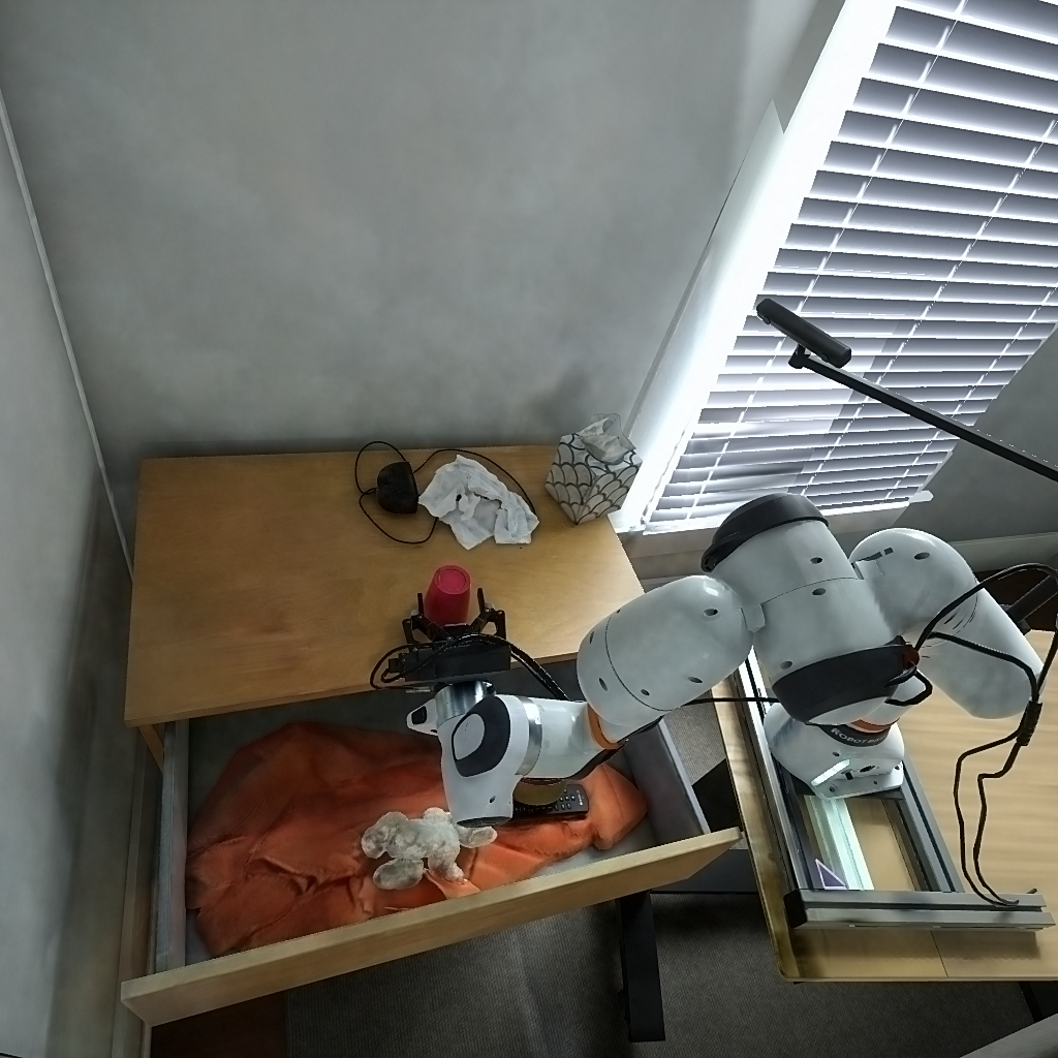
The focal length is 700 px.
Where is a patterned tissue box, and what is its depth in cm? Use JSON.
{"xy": [602, 448], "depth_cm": 122.9}
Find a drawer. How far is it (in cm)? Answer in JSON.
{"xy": [190, 752], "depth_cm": 109.6}
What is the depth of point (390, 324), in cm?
117.6
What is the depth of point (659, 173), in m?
1.10
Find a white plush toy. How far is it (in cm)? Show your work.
Location: (406, 871)
Edge pixels: (365, 853), (495, 838)
Size in pixels = √((495 - 365)² + (853 - 838)²) = 131 px
Physical size ≈ 18.6 cm
Depth = focal length · physical size / size in pixels = 700 · 18.6 / 131 = 99.4 cm
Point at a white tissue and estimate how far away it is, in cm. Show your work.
Location: (481, 514)
Edge pixels: (435, 474), (517, 542)
Size in pixels = √((517 - 435)² + (542 - 474)²) = 107 px
Physical size ≈ 19.2 cm
Depth = focal length · physical size / size in pixels = 700 · 19.2 / 107 = 125.6 cm
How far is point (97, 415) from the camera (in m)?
1.15
